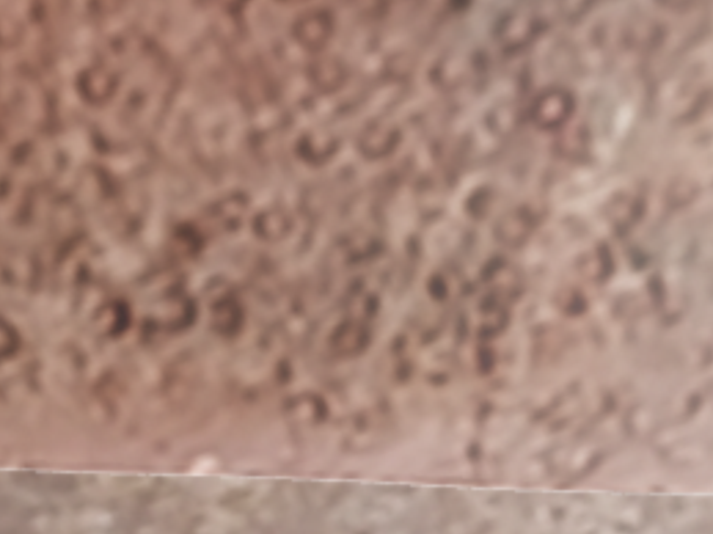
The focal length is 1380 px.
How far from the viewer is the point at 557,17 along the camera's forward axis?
12.5 cm

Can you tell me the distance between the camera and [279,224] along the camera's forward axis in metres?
0.128

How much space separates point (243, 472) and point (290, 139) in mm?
35

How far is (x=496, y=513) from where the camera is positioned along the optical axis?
17.0 centimetres

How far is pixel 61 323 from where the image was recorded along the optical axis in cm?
13.0

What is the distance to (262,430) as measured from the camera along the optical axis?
5.34 inches

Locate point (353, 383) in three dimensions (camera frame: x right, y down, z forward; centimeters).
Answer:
(0.0, 1.1, 13.5)

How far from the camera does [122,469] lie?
0.136 metres

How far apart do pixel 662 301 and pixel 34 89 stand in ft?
0.205

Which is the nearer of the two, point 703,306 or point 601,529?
point 703,306

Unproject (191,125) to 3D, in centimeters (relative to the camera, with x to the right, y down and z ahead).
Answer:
(-1.5, -1.3, 12.4)

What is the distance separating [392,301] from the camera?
132 mm

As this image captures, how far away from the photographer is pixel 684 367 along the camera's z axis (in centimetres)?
13.8

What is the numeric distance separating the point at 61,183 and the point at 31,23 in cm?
1.5

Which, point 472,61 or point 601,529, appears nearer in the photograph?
point 472,61

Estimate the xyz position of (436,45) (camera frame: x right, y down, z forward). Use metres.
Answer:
(0.007, -0.020, 0.124)

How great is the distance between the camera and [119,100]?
12.3cm

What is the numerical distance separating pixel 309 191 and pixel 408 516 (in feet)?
0.187

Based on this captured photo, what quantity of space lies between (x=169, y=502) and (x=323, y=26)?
0.069 metres
